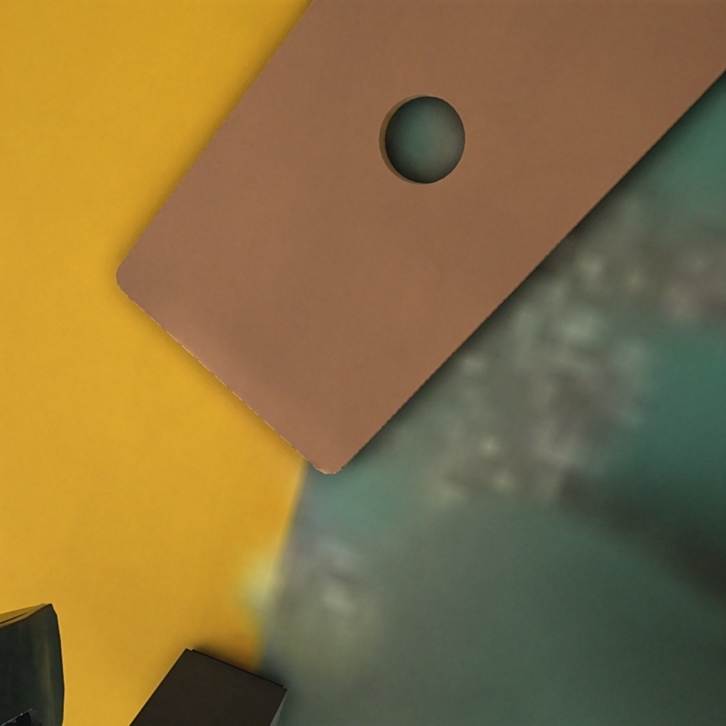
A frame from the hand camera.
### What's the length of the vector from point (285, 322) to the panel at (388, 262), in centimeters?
approximately 3.9 centimeters

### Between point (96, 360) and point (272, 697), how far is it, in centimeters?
approximately 13.9 centimeters

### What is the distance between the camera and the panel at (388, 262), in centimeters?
approximately 25.0 centimeters

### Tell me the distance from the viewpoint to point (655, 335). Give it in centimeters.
approximately 24.8 centimeters

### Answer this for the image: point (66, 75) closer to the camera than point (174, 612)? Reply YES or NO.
YES

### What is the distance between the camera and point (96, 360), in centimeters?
approximately 29.3 centimeters

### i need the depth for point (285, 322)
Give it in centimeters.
approximately 26.3 centimeters

